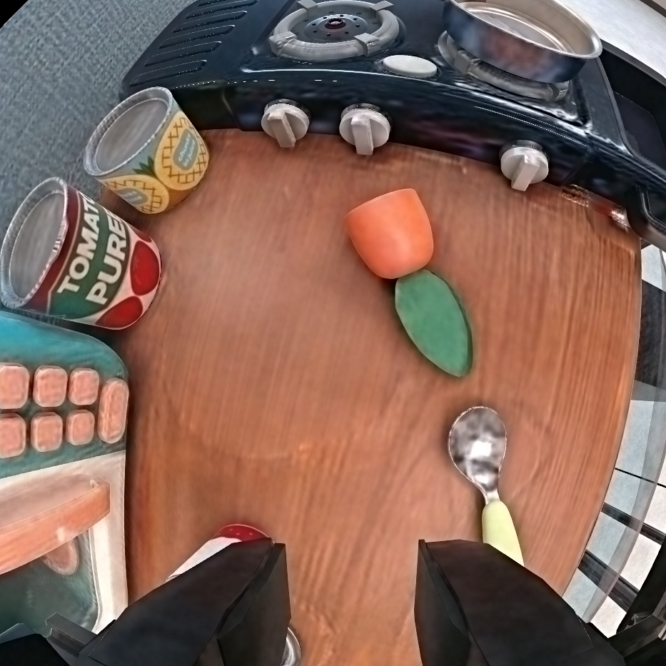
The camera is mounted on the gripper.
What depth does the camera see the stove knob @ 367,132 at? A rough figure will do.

Looks like 15 cm.

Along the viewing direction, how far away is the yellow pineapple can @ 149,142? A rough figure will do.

14 cm, roughly.

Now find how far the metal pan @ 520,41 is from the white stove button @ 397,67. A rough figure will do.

They're about 7 cm apart.

